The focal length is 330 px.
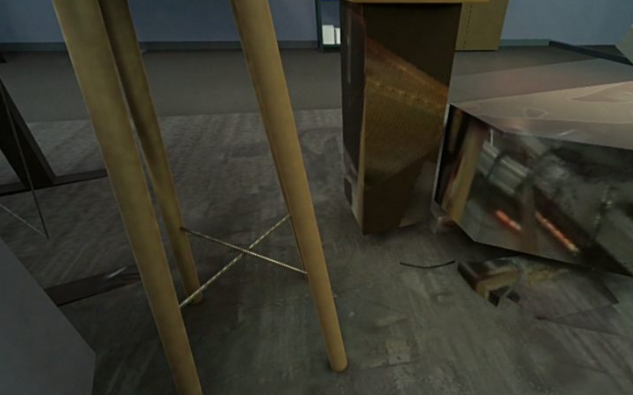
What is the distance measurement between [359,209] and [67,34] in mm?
716

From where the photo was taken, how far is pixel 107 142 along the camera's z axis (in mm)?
409

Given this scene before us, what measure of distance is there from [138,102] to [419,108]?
56.5 centimetres

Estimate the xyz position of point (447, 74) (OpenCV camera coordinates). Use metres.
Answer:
(0.315, -0.284, 0.766)

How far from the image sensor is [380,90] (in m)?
0.748

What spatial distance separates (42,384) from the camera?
0.425 m

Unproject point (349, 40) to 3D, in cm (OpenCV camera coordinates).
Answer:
(9.0, -36.8, 82.6)

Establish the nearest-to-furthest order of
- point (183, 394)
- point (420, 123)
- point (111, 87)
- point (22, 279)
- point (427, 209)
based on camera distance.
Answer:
point (111, 87), point (22, 279), point (183, 394), point (420, 123), point (427, 209)

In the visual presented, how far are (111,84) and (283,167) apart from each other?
195 millimetres

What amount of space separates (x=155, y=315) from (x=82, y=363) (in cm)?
13.4

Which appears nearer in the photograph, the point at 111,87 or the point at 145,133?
the point at 111,87

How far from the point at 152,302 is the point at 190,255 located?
0.283 metres

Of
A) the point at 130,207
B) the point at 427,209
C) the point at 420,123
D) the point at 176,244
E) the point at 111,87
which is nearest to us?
the point at 111,87

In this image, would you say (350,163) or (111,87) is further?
(350,163)

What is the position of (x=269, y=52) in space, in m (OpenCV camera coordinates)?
(-0.046, -0.161, 0.405)

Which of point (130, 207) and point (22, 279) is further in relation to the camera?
point (22, 279)

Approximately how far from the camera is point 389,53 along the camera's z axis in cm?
71.4

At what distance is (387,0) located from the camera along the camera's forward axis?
65.4cm

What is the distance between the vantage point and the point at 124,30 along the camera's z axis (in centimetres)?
51.9

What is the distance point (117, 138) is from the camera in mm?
410

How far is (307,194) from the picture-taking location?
0.487 metres

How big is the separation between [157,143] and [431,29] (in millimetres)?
582

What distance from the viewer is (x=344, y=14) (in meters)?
0.845
